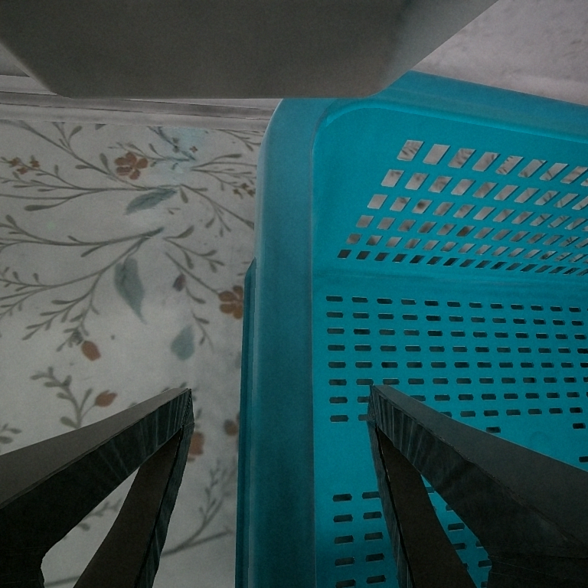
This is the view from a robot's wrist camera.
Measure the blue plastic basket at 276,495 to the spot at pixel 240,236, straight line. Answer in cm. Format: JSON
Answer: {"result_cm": 14.9}
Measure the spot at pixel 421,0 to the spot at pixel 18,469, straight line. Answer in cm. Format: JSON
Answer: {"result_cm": 6.6}
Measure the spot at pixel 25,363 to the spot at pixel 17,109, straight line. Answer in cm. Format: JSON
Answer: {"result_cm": 14.2}
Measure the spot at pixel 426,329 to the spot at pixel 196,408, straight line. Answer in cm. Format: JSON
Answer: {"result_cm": 13.3}
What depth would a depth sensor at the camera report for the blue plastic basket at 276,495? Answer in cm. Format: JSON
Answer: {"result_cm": 7.3}
